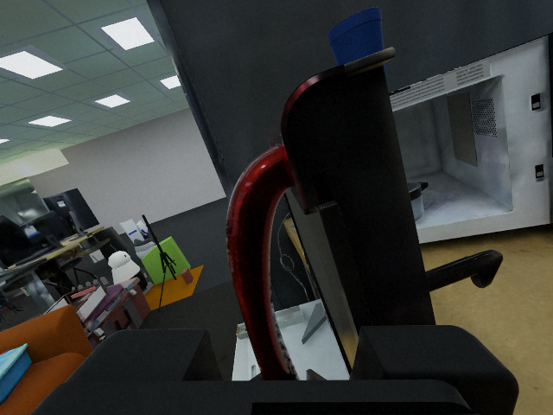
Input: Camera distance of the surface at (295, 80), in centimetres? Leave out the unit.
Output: 83.1
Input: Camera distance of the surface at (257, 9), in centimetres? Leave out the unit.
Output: 77.2
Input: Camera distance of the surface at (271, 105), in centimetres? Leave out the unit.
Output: 83.7
